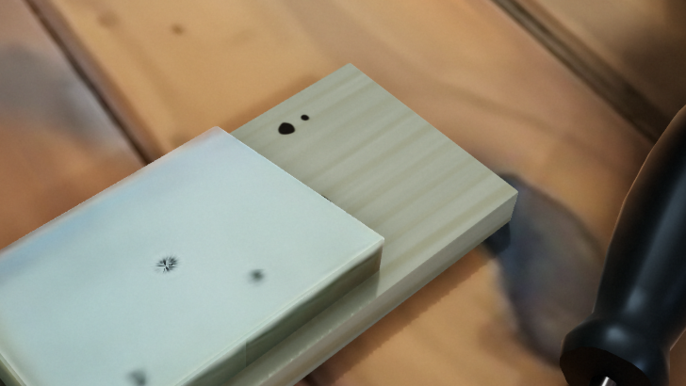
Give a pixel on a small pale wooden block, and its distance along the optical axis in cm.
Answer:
(178, 304), 22.2 cm

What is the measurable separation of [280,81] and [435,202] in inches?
2.51

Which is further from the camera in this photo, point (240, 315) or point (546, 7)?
point (546, 7)

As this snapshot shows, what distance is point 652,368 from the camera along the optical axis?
22.3 centimetres

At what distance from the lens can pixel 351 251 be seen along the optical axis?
234mm

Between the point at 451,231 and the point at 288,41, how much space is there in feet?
0.278

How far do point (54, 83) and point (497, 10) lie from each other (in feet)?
0.416

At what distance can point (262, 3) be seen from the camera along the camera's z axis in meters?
0.320

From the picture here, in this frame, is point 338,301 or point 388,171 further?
point 388,171

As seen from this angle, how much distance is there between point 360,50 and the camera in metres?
0.310

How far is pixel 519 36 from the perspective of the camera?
319 millimetres

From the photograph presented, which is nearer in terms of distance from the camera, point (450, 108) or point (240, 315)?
point (240, 315)

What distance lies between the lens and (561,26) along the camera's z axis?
323mm

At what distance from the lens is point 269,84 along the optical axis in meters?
0.299

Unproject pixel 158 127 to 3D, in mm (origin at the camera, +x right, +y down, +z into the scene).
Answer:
(-47, -17, 285)

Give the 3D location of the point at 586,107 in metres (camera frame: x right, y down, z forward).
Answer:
(0.065, -0.023, 0.302)

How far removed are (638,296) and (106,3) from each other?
0.169 meters

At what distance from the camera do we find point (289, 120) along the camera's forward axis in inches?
10.79
